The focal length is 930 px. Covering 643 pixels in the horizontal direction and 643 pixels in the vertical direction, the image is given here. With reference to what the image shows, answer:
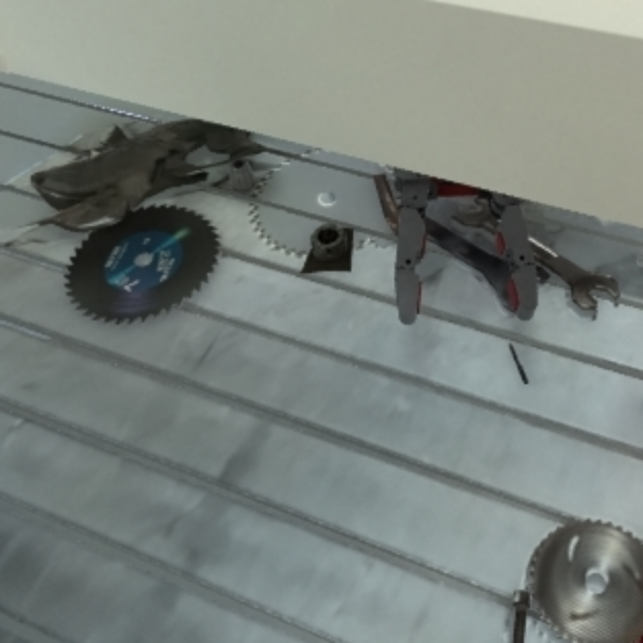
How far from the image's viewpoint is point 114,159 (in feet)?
4.068

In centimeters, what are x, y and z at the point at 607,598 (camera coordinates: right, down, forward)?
(25.2, 23.9, 85.1)

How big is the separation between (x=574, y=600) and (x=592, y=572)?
0.102 ft

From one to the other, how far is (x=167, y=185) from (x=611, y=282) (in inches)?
22.96

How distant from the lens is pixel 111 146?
51.51 inches

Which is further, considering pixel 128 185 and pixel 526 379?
pixel 128 185

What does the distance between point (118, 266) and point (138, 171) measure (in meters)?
0.134

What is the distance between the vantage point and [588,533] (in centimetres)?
88.7

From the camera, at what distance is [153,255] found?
3.874ft

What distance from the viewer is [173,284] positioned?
1147 millimetres

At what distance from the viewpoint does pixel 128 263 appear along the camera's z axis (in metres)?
1.179

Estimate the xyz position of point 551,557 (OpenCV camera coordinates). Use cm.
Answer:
(21.0, 21.0, 88.0)

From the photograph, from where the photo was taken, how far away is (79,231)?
1227 millimetres

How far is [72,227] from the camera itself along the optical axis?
1218mm

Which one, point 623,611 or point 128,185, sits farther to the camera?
point 128,185

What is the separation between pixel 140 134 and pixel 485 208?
502 millimetres

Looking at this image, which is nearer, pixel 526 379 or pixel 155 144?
pixel 526 379

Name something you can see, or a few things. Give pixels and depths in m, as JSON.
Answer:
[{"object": "blue black saw blade", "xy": [103, 292], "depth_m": 1.157}, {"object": "dark olive cloth", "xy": [101, 196], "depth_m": 1.231}, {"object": "silver saw blade", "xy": [602, 611], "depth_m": 0.846}]
